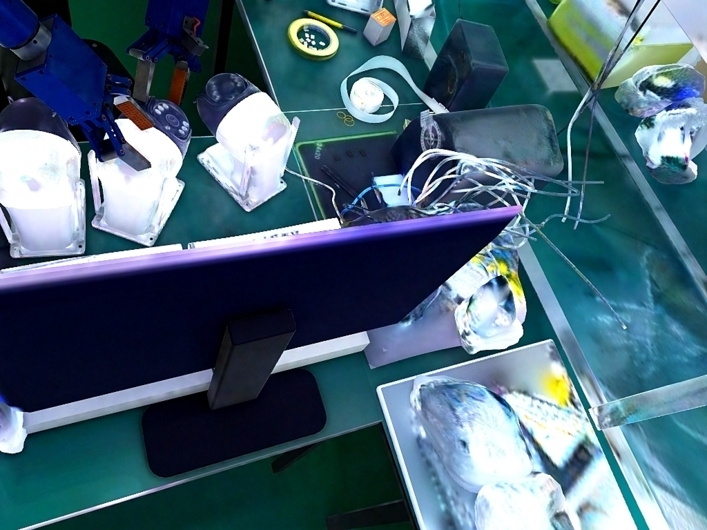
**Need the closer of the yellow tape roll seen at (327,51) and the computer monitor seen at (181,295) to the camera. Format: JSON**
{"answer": "computer monitor"}

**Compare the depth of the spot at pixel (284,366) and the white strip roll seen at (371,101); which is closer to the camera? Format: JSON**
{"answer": "spot at pixel (284,366)"}

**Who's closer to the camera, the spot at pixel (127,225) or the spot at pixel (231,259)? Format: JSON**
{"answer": "spot at pixel (231,259)"}

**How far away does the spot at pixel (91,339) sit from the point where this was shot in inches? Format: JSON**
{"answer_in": 20.2}

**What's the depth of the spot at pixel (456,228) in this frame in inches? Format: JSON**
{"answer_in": 22.9}

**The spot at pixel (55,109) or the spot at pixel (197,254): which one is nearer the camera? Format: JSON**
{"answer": "spot at pixel (197,254)"}

